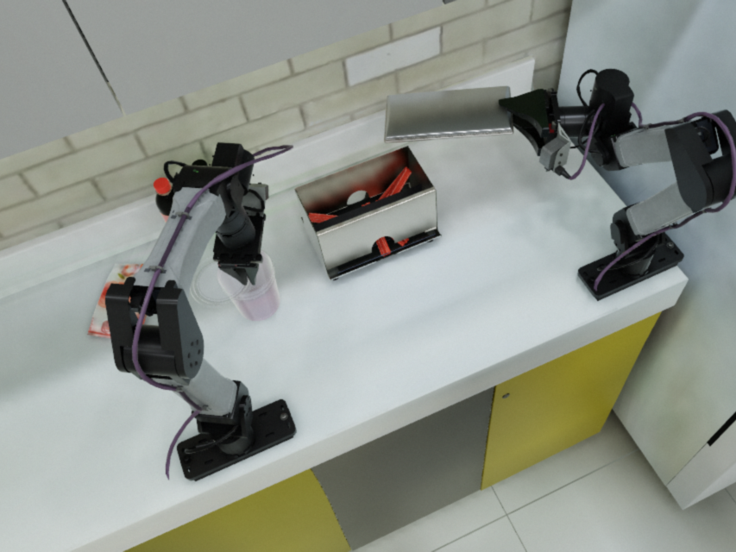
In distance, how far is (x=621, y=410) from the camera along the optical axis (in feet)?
6.464

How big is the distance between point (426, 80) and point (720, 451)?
107.1 centimetres

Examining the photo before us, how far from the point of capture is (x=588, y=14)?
54.16 inches

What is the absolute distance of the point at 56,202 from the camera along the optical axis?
1.338 m

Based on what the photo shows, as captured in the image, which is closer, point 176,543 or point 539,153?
point 539,153

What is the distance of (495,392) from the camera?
1386mm

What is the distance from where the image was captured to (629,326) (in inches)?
55.60

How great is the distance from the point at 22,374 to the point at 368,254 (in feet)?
2.300

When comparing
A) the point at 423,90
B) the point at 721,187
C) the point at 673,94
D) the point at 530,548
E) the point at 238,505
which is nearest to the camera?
the point at 721,187

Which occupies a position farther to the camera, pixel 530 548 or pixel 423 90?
pixel 530 548

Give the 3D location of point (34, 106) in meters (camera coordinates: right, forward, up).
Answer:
(-0.351, 0.736, 0.179)

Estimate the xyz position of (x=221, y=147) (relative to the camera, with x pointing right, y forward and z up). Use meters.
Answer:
(-0.223, 1.052, 0.195)

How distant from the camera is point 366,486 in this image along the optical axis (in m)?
1.528

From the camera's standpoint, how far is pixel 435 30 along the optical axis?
54.31 inches

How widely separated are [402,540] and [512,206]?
1062mm

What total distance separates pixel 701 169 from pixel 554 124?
311mm

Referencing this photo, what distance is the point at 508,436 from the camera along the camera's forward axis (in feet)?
5.481
